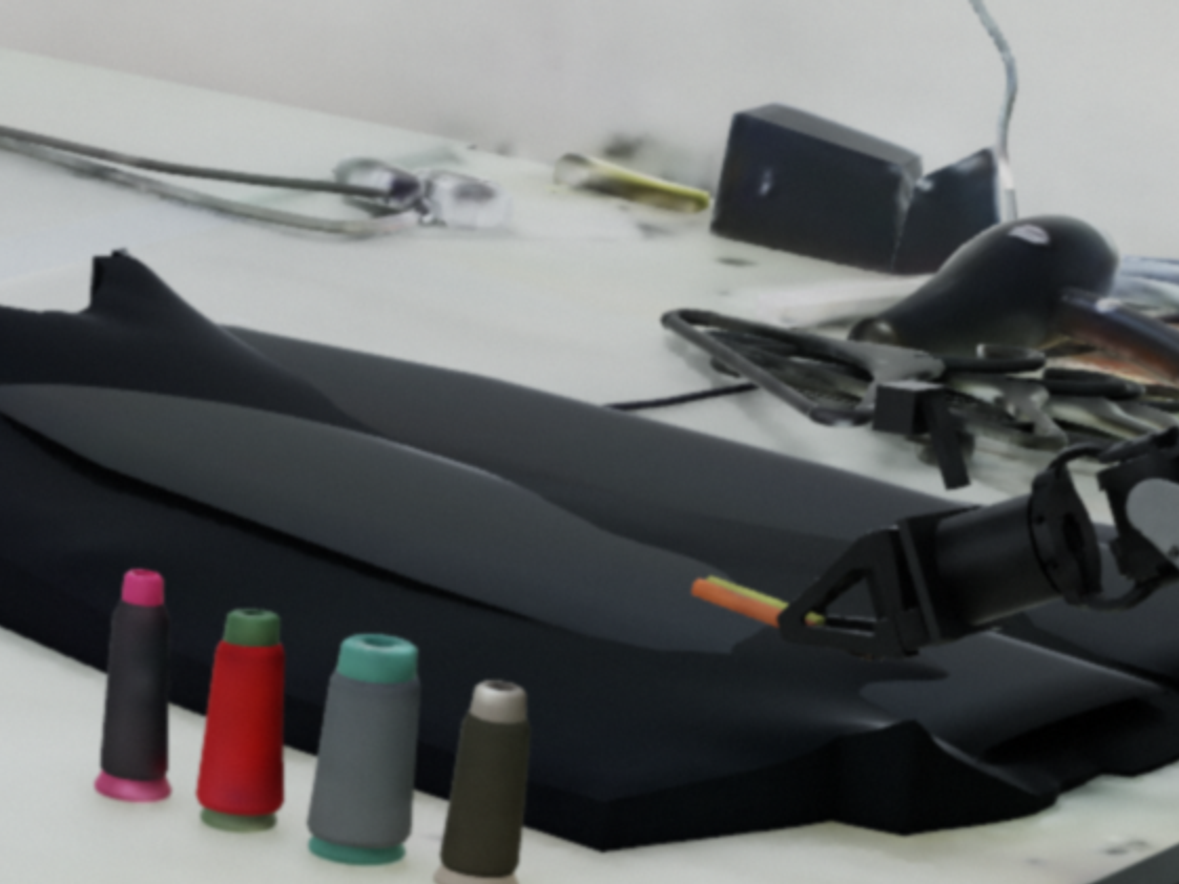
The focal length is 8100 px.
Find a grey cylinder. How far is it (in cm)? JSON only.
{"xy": [362, 712], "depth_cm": 410.1}
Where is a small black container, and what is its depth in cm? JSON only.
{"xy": [808, 196], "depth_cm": 570.9}
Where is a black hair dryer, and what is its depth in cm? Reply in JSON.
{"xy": [1020, 295], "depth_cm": 541.8}
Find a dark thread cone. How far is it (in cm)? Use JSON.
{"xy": [488, 788], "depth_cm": 407.9}
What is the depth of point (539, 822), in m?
4.214
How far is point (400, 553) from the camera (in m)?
4.510
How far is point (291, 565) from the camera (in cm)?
450.5
